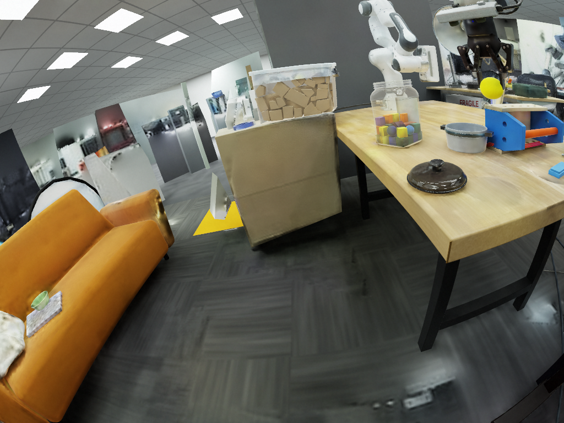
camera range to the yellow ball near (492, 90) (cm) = 34.5
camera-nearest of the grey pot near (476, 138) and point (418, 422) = grey pot near (476, 138)
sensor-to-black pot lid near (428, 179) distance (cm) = 38.3
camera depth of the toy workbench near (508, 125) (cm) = 38.8
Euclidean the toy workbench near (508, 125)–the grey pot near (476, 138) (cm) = 9.7
